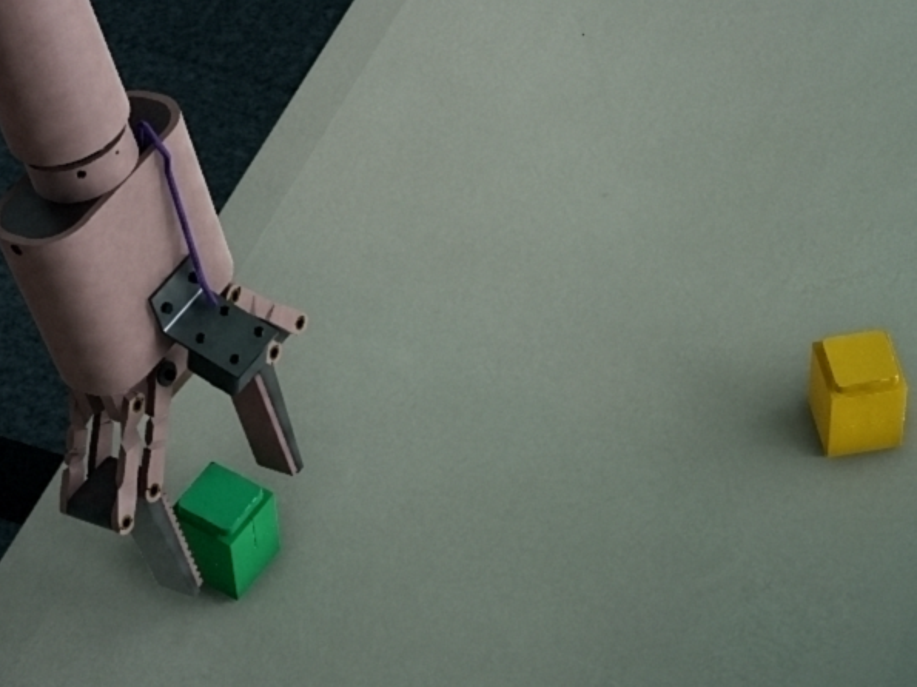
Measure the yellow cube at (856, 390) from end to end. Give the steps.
Actual size ≈ 5.2 cm
Edges: (848, 334), (866, 451)
Apparent size = √((866 − 848)² + (451 − 334)²) = 118 px
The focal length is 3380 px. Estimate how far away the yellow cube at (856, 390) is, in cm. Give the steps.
Depth = focal length × actual size ÷ apparent size = 3380 × 5.2 ÷ 118 = 148.9 cm
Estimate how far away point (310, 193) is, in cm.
154.9
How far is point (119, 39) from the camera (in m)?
2.751
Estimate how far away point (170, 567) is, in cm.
135.5
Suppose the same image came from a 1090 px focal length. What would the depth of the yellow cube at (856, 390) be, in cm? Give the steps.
Depth = focal length × actual size ÷ apparent size = 1090 × 5.2 ÷ 118 = 48.0 cm
